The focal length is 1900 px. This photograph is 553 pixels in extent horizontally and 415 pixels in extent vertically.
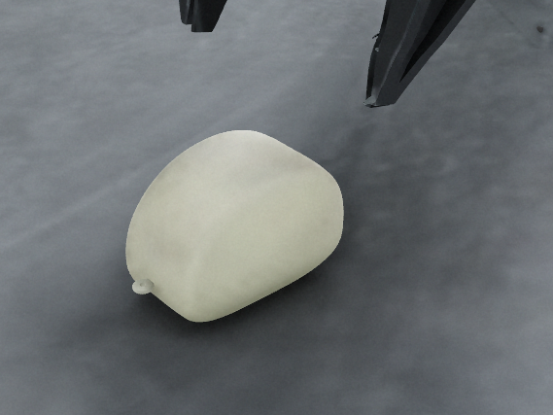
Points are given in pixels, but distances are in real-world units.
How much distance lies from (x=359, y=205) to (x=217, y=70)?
0.099 metres

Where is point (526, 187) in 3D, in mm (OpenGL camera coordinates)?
(81, 7, -615)

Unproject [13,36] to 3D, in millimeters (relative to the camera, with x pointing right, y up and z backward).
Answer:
(-97, 63, -703)

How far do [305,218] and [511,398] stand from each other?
3.19 inches

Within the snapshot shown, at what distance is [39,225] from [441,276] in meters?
0.128

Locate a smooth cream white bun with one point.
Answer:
[229, 190]

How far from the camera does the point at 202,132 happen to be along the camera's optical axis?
25.39 inches

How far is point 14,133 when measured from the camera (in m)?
0.646

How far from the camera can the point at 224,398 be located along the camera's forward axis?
528 millimetres

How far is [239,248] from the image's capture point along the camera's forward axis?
542mm

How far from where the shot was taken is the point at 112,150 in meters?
0.637

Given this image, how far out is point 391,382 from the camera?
533mm

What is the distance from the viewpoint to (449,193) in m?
0.612

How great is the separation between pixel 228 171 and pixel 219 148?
0.039 feet

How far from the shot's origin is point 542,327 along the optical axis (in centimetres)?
55.3
